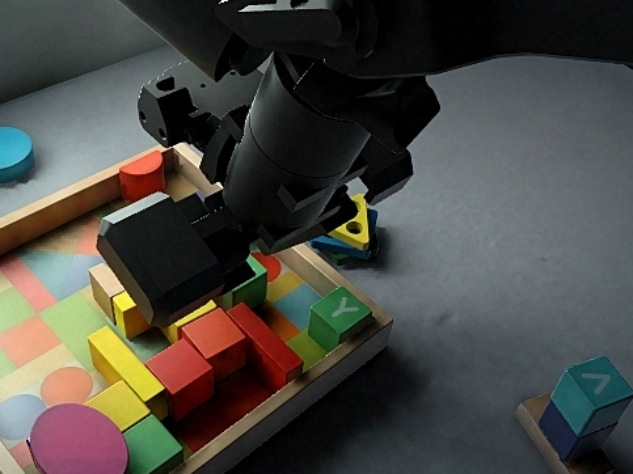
I want to know how far the long yellow block @ (112, 356) is from the spot at (135, 439). Report lengths in millimetres. Answer: 57 millimeters
Distance between the teal cube @ (602, 393) and the magenta round block @ (67, 431) please
Report lengths in millimetres. Answer: 286 millimeters
checking depth order, the green cube @ (341, 313) or the magenta round block @ (67, 431) nearer the camera? Answer: The magenta round block
Identify whichever of the spot at (451, 304) and the long yellow block @ (112, 356) lies farther from the camera. Answer: The spot at (451, 304)
closer to camera: the teal cube @ (602, 393) or the spot at (323, 17)? Answer: The spot at (323, 17)
